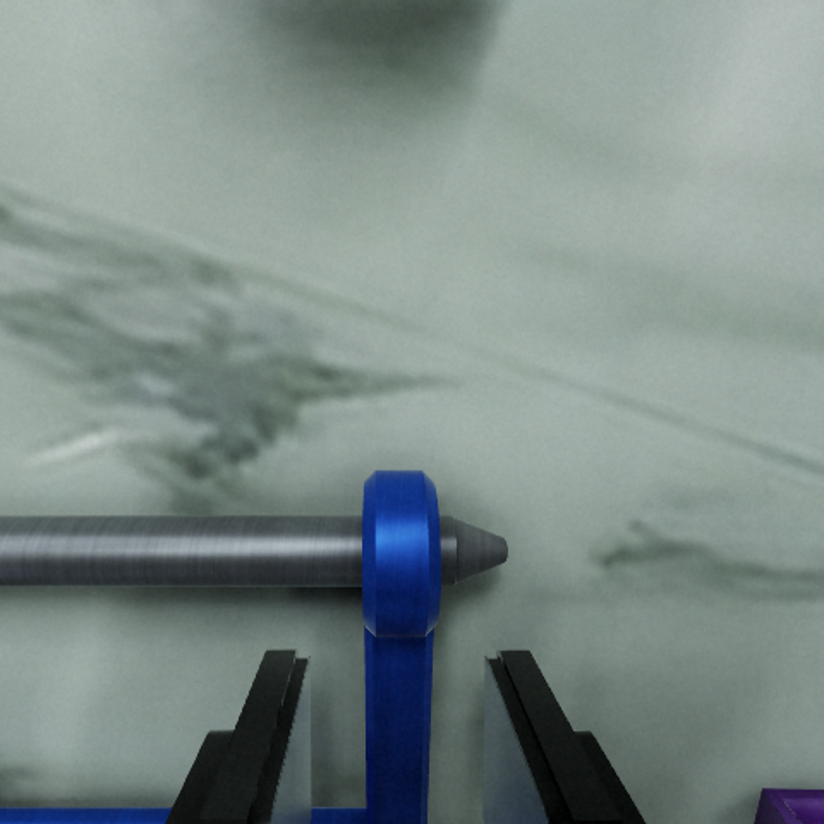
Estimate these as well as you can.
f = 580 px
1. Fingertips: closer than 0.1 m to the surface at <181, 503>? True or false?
True.
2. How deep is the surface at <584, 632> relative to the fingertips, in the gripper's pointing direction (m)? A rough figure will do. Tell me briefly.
The surface at <584, 632> is 0.02 m ahead.
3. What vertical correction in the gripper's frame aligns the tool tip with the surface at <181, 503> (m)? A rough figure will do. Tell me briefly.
Shift 0.04 m up.
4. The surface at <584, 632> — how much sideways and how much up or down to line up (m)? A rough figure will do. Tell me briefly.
Move 0.04 m right and 0.01 m up.
